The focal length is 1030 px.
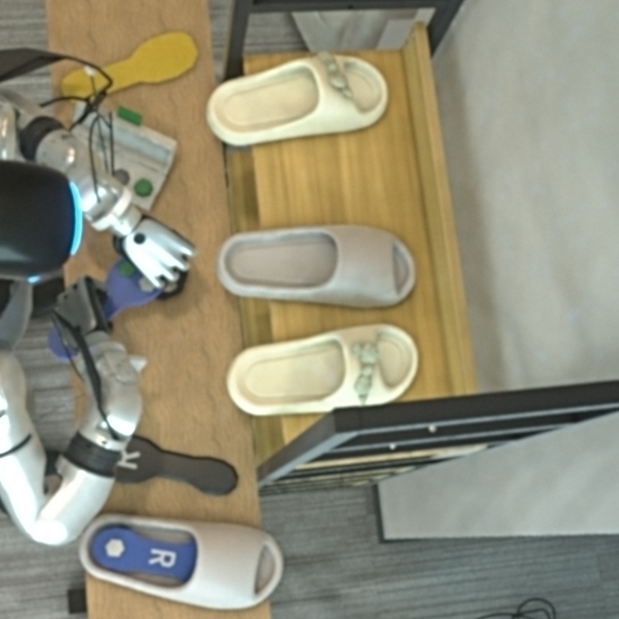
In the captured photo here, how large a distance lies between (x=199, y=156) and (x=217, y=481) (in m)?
0.47

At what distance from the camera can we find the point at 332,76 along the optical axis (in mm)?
1381

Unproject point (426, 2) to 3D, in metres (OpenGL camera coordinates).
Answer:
(0.152, 0.399, -1.340)

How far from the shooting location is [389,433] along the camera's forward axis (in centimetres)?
102.0

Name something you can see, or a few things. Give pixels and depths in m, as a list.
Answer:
- cream slipper (295, 86): 1.437 m
- insole (174, 559): 1.347 m
- liner (176, 57): 1.540 m
- greyish-pink slipper (388, 265): 1.367 m

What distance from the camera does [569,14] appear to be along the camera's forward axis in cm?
107.9

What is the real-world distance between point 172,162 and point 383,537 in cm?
100.7

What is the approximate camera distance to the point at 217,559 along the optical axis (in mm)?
1321

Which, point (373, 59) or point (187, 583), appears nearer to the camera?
point (187, 583)

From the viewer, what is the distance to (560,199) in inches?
44.77

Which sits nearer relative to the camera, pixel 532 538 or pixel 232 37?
pixel 232 37

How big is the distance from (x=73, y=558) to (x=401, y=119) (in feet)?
3.85

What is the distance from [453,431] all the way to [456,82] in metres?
0.62

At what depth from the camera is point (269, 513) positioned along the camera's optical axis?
217.5 cm

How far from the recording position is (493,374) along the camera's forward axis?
1401mm

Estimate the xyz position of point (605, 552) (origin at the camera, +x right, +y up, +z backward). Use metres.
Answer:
(0.653, -0.536, -2.260)

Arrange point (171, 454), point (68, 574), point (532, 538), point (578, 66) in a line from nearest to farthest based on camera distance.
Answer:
point (578, 66)
point (171, 454)
point (68, 574)
point (532, 538)

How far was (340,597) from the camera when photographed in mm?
2157
